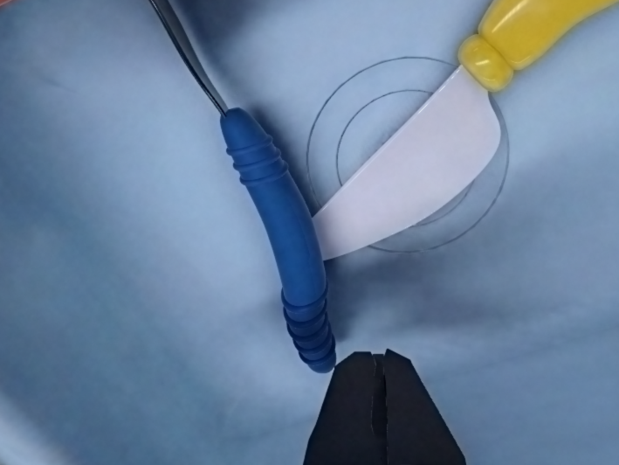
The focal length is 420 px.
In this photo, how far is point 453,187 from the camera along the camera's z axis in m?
0.121

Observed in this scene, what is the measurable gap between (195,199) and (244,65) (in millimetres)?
44

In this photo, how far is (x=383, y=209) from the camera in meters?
0.128

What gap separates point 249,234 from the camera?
5.49 inches

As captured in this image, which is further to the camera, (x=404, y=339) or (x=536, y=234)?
(x=404, y=339)

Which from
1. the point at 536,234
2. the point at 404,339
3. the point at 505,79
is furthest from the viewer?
the point at 404,339

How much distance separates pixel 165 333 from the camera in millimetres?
147

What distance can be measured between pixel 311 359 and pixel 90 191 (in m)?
0.084

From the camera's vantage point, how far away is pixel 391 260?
5.48 inches

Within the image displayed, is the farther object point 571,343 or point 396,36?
point 571,343

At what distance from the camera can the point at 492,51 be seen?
0.333 ft

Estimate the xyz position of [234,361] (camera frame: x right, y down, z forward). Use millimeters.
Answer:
(-27, 48, 160)

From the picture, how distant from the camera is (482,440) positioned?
123 millimetres

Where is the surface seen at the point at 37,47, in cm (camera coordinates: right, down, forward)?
(-7.3, -5.0, 12.2)

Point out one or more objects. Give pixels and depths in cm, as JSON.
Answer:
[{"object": "blue handled fork", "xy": [256, 154], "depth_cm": 10.6}]

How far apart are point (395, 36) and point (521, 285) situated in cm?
9.0

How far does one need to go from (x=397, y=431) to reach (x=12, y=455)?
9.0cm

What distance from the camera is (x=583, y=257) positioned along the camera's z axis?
13.2cm
